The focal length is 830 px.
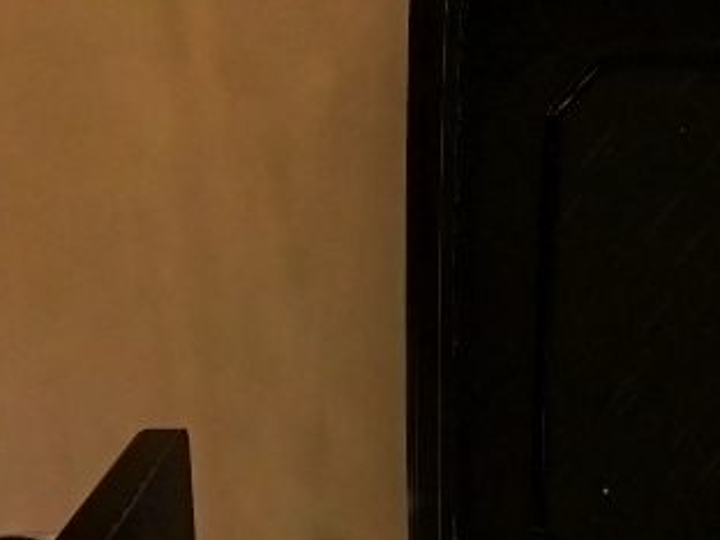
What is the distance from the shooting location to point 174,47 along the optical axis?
18.9cm

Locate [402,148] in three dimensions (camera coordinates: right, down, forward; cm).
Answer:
(1.1, -2.9, 20.1)

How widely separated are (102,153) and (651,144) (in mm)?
133

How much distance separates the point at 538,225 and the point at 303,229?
6.0cm

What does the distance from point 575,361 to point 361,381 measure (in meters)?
0.06

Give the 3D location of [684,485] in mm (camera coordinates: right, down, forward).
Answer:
(93, 62, 227)

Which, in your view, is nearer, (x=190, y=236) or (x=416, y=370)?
(x=416, y=370)

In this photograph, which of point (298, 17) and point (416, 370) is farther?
point (298, 17)

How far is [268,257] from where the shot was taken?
0.659ft

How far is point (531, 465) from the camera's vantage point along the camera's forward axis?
0.22m

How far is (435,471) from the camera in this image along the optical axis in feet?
0.56

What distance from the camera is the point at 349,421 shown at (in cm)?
21.1

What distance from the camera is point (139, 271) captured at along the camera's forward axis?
0.645ft

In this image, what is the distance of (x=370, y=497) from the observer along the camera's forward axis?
21.6cm

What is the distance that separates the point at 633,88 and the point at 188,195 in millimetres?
112

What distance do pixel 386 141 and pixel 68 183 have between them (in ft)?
0.24

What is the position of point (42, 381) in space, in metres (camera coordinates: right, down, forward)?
(-0.074, 0.026, 0.198)

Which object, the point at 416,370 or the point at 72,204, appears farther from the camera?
the point at 72,204

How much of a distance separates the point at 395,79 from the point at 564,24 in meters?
0.04

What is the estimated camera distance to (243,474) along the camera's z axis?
0.21 meters

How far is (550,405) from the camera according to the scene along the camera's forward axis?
21.6 centimetres
